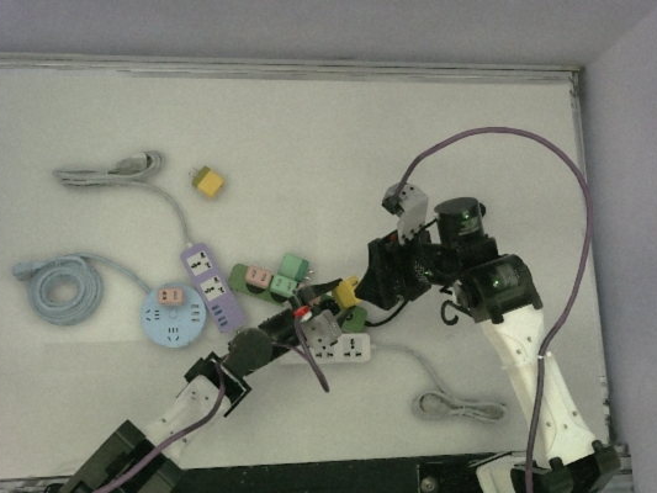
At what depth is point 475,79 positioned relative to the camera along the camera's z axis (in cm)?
137.7

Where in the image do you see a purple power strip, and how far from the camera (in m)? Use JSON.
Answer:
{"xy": [232, 312], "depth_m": 1.181}

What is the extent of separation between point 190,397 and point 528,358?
429 mm

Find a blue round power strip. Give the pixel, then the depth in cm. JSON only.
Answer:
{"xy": [154, 322], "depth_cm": 116.4}

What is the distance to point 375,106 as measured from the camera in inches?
51.88

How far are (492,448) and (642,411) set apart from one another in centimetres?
26.6

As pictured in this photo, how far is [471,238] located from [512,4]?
0.509 metres

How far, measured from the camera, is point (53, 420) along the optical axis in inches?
45.09

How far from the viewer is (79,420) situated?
1.150 m

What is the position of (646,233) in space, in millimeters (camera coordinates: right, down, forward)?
(549, -22, 1180)

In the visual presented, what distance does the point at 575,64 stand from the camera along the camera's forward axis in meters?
1.401

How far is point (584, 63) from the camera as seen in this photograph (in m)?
1.396

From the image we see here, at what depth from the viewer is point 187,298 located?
1.178 meters

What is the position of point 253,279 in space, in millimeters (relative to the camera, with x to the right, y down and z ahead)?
(-125, 55, 1150)

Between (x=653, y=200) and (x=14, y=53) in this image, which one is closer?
(x=653, y=200)

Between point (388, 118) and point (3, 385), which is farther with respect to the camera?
point (388, 118)

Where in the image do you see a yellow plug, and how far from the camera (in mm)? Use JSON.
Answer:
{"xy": [202, 179], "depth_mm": 1224}

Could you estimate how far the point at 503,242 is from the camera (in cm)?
129.5

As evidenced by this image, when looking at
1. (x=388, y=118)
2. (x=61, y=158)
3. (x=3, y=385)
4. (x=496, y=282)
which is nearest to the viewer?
(x=496, y=282)

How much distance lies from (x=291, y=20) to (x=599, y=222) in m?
0.704
